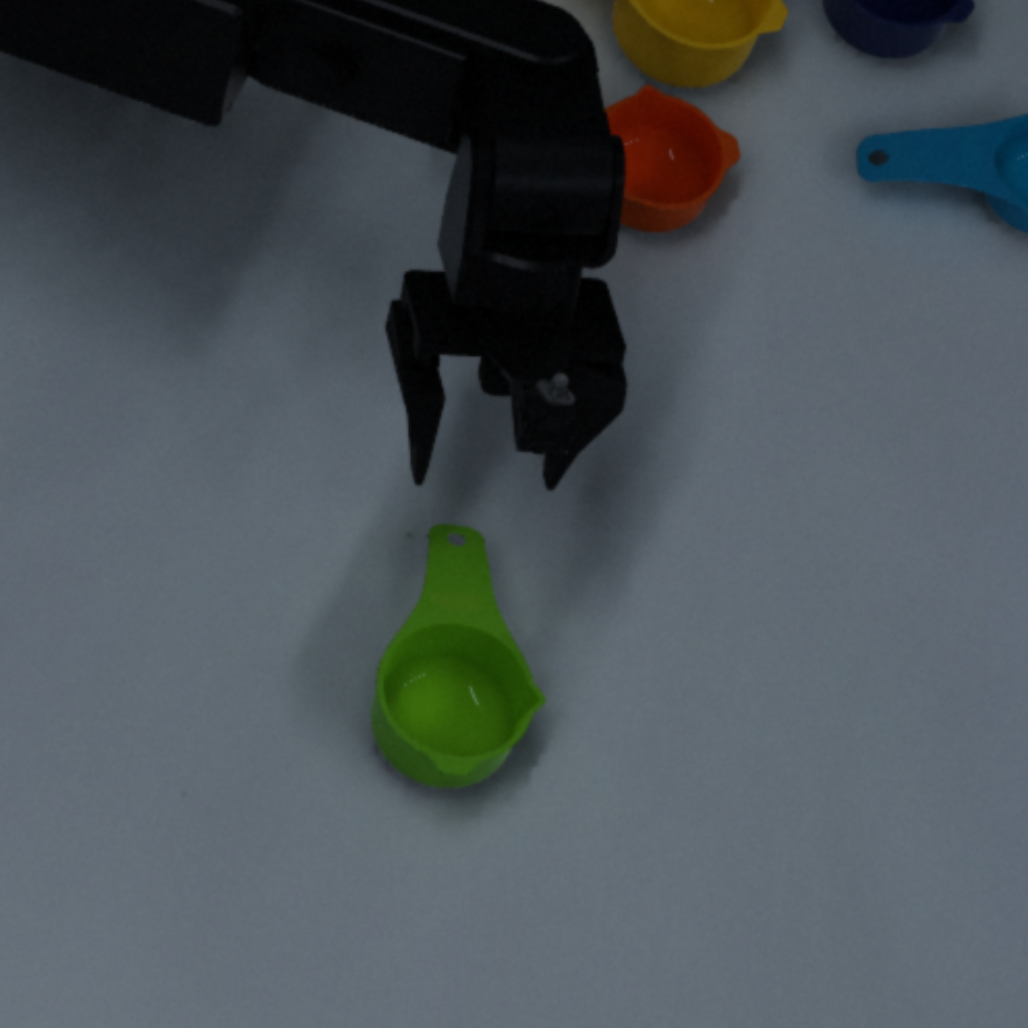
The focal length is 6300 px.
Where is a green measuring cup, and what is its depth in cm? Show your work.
Position in the image: (459, 660)
Opposite edges: (394, 636), (540, 690)
Apparent span = √((540 - 394)² + (690 - 636)²) = 156 px
Real span ≈ 7.7 cm
Distance = focal length × real span / apparent span = 6300 × 7.7 / 156 = 311.0 cm
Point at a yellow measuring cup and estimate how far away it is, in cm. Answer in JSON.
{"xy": [703, 25], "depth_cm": 339.6}
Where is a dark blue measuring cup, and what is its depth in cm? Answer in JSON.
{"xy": [904, 7], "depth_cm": 343.2}
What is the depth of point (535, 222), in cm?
300.8
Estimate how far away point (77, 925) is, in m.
3.04
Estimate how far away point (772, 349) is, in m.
3.30
